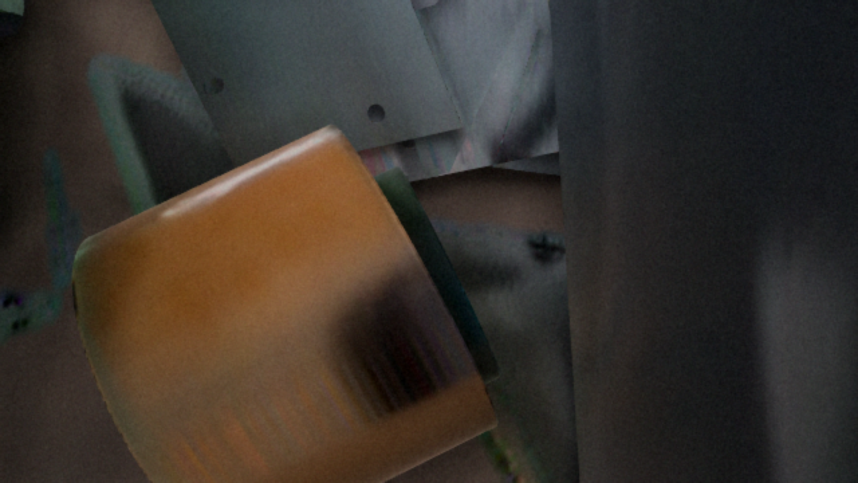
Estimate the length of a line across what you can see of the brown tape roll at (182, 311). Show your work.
Actual span ≈ 5.3 cm
Edges: (111, 418), (427, 269)
Span in pixels = √((427 - 111)² + (418 - 269)²) = 349 px
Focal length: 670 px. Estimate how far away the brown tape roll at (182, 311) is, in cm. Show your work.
Distance = focal length · actual span / span in pixels = 670 · 5.3 / 349 = 10.2 cm
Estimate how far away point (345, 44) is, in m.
0.159
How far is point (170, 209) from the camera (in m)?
0.118
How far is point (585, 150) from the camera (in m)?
0.114
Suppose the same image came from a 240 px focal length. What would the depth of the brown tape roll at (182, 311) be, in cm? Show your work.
Distance = focal length · actual span / span in pixels = 240 · 5.3 / 349 = 3.6 cm
